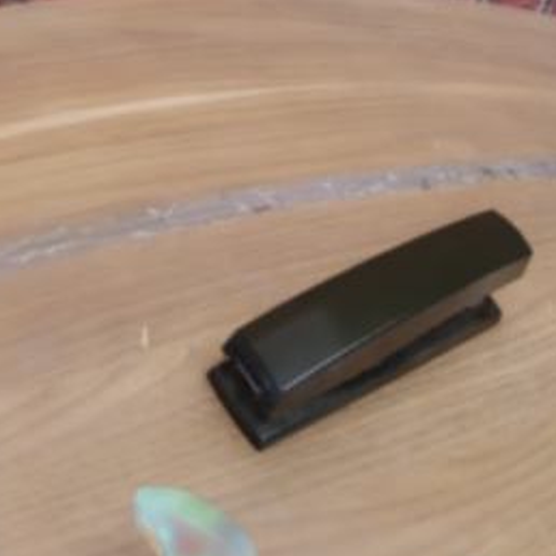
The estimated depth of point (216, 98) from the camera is 0.392 metres.
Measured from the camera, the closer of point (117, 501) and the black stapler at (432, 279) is point (117, 501).
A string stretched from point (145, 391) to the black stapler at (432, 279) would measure 0.122 metres.
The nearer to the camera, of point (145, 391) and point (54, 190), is point (145, 391).
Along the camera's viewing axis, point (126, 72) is 0.394 metres out.
